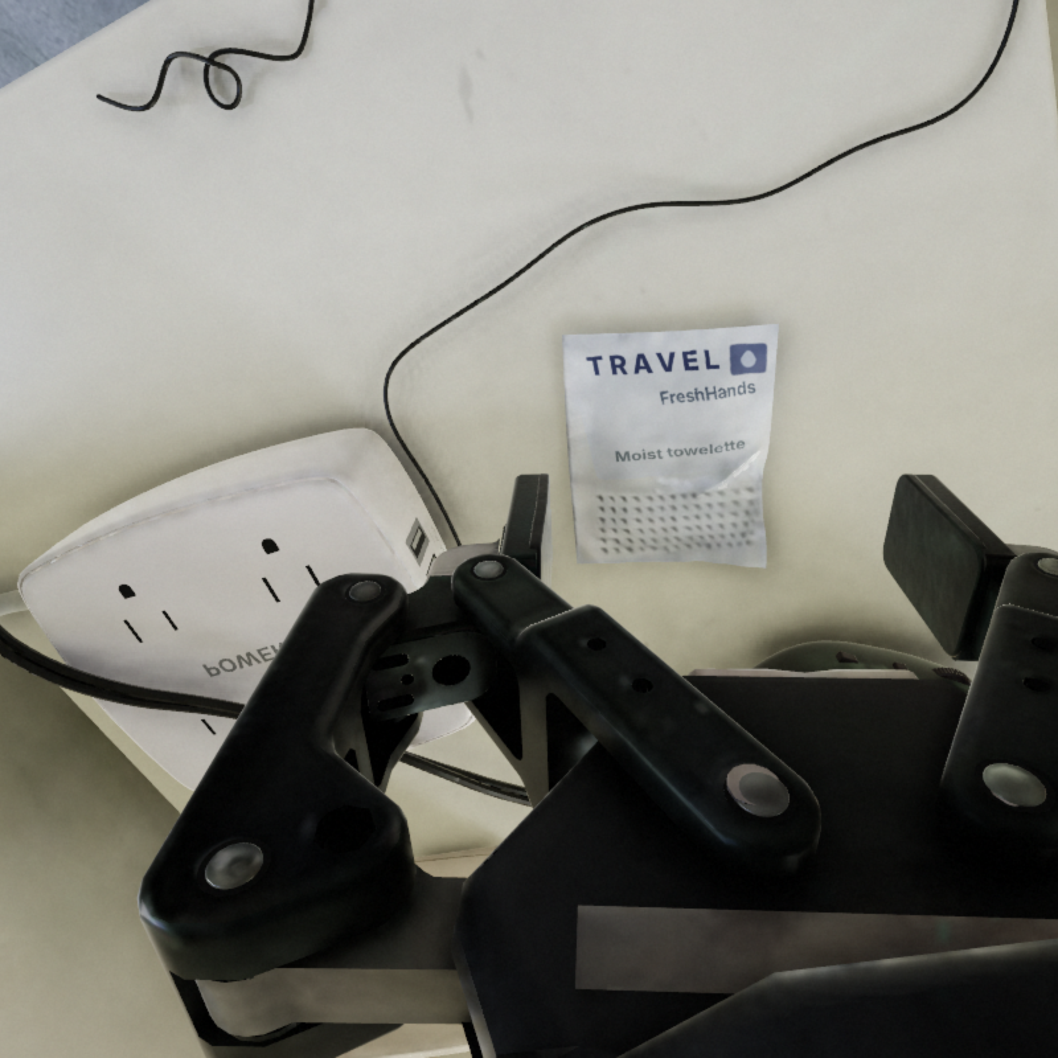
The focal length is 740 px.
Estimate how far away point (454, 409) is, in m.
0.221
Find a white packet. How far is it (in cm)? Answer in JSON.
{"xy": [704, 447], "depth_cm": 22.0}
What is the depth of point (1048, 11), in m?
0.323
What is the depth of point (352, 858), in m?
0.070
